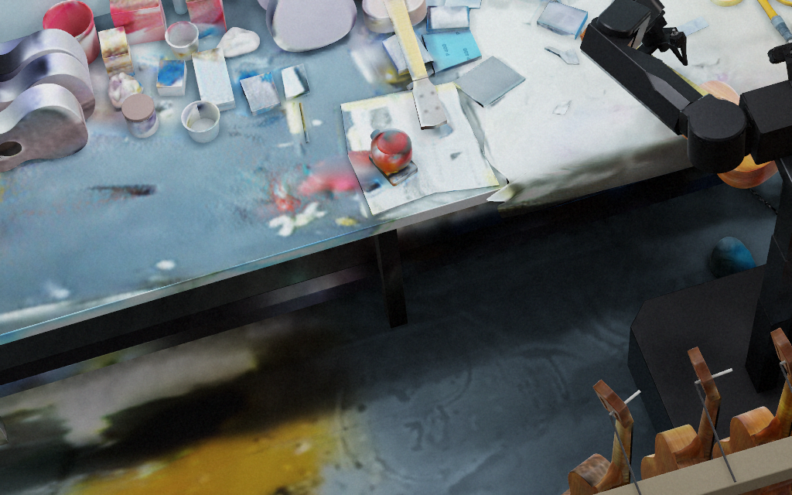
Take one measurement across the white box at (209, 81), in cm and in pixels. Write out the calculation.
True size ≈ 7.7 cm
Endpoints: (198, 84), (228, 77)
Apparent size = sqrt((228 - 198)^2 + (84 - 77)^2) = 31 px
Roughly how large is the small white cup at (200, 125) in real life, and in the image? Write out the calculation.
True size ≈ 10.0 cm
Endpoints: (200, 100), (200, 142)
Apparent size = 142 - 100 = 42 px
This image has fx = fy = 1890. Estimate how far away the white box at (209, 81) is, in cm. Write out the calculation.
Distance from the camera = focal length * true size / apparent size = 1890 * 7.7 / 31 = 469.5 cm
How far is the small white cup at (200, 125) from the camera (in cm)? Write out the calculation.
Distance from the camera = focal length * true size / apparent size = 1890 * 10.0 / 42 = 450.0 cm
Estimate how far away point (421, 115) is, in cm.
447.4
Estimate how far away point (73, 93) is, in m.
4.513
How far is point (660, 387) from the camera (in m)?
4.750
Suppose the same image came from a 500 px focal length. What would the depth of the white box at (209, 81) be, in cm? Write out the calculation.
Distance from the camera = focal length * true size / apparent size = 500 * 7.7 / 31 = 124.2 cm
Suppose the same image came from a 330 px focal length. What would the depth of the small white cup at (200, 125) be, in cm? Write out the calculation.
Distance from the camera = focal length * true size / apparent size = 330 * 10.0 / 42 = 78.6 cm
